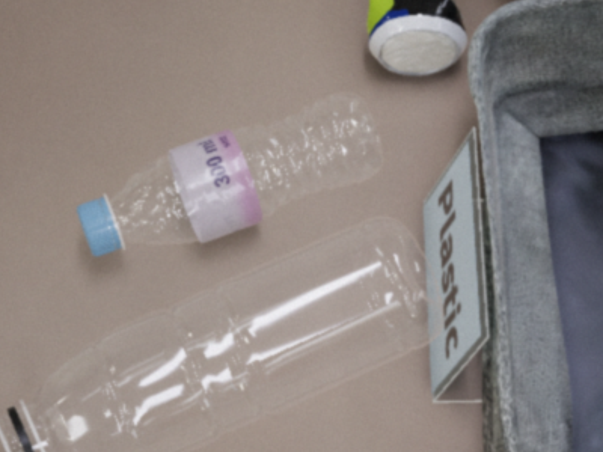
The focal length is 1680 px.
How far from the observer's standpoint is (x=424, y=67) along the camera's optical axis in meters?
0.97

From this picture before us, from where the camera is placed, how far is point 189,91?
38.90 inches

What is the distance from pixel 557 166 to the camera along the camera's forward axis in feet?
3.11

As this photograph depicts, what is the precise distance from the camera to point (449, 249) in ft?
2.91

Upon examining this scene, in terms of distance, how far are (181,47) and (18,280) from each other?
17.8cm

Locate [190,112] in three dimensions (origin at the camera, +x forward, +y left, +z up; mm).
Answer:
(980, 65, 66)

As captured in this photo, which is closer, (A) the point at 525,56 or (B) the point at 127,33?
(A) the point at 525,56

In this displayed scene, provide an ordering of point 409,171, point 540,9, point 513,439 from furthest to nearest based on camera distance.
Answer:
point 409,171 > point 540,9 > point 513,439

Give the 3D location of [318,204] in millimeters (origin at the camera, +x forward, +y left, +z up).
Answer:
(946, -10, 12)

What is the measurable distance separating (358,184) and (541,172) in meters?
0.10

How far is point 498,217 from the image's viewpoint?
0.90 meters

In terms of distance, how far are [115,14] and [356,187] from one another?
19.1 centimetres

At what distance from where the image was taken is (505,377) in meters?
0.80

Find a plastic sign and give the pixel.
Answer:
[448,225]

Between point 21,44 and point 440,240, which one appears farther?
point 21,44

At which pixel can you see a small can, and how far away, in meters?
(400, 23), 0.942 meters

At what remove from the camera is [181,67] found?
1.00 m

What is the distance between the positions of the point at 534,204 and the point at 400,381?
0.13 metres

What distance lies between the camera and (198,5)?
1019 mm

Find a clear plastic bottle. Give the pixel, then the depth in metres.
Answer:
(255,163), 0.901 metres
